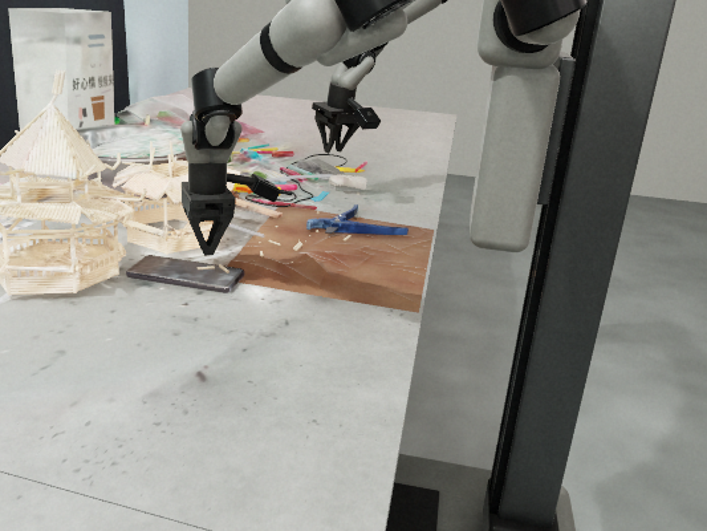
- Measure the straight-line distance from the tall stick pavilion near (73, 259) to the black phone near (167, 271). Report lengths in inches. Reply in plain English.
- 5.9 inches
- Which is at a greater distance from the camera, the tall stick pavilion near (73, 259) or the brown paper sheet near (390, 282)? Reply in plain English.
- My answer is the brown paper sheet.
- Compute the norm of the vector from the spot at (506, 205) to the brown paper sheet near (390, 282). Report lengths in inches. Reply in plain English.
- Approximately 8.5 inches.
